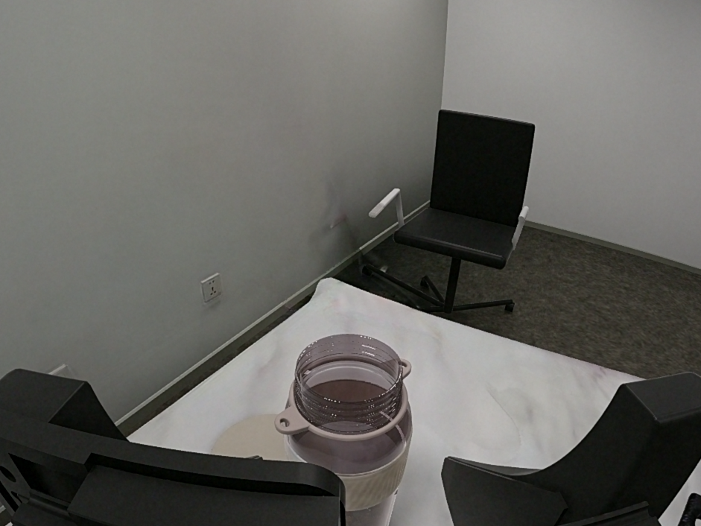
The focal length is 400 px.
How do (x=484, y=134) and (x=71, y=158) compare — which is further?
(x=484, y=134)

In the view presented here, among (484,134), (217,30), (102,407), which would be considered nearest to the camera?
(102,407)

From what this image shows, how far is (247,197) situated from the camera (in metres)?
1.478

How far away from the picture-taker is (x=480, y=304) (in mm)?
1833

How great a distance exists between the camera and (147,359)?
121.0 centimetres

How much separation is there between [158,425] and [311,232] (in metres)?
1.582

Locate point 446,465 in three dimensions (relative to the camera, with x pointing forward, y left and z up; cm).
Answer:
(13.9, -3.7, -8.0)

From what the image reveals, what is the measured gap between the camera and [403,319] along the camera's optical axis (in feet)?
1.966

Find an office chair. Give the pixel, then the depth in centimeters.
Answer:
(486,173), 164.8 centimeters

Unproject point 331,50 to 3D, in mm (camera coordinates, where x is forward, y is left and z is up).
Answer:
(1656, 94, 986)

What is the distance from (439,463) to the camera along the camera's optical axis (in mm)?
362

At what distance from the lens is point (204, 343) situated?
4.767 ft

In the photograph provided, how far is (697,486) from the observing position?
0.279m

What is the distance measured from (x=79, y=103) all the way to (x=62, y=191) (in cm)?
23.1

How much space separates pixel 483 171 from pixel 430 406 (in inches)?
56.41

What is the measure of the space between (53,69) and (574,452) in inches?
44.24

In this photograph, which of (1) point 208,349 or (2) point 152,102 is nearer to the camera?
(2) point 152,102

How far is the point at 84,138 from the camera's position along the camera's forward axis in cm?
84.2
